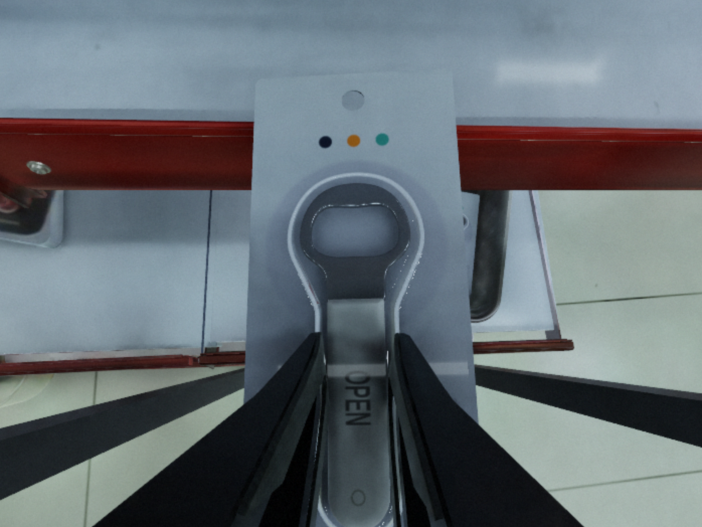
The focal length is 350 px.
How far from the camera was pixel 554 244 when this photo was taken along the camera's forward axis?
4.328ft

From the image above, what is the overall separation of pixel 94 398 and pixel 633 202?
2.074 meters

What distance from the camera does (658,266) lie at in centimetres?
131.6

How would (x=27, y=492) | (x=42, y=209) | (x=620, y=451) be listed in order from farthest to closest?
(x=620, y=451) → (x=27, y=492) → (x=42, y=209)

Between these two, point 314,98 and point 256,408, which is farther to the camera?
point 314,98

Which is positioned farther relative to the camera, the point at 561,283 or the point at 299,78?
the point at 561,283

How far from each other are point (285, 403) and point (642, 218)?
5.773 ft

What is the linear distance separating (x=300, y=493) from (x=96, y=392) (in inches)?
54.13

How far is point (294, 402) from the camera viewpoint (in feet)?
0.218

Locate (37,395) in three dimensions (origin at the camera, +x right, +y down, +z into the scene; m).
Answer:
(-0.978, 0.413, 1.138)

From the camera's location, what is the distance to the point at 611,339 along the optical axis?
124.4 cm

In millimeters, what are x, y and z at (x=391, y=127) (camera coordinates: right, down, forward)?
(15, -48, 124)

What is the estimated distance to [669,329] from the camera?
1261 mm

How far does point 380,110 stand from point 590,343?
1.448 meters

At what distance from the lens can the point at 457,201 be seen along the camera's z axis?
117 mm

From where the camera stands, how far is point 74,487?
1084 mm

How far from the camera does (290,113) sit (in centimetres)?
12.8
